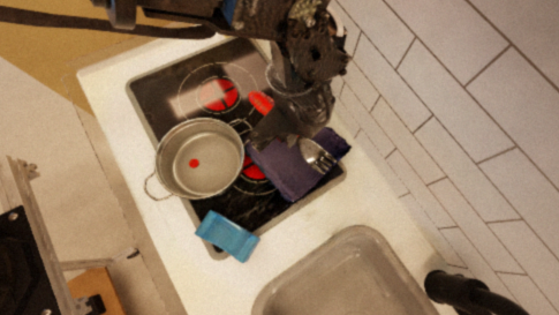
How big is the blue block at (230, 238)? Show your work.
Physical size: about 6.4 cm
Edge pixels: (202, 221), (253, 252)
Size in pixels = sqrt((253 - 202)^2 + (252 - 221)^2) = 60 px
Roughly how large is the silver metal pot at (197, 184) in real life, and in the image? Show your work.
Physical size: about 9.9 cm
Edge pixels: (154, 159), (244, 159)
Size in pixels = 244 - 154 = 90 px
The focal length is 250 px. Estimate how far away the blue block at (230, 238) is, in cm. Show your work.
Depth = focal length * physical size / size in pixels = 250 * 6.4 / 60 = 26.7 cm
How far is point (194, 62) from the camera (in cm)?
36.2
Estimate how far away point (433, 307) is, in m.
0.287
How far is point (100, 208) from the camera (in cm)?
92.5
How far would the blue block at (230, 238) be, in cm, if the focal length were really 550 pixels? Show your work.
Depth = focal length * physical size / size in pixels = 550 * 6.4 / 60 = 58.7 cm
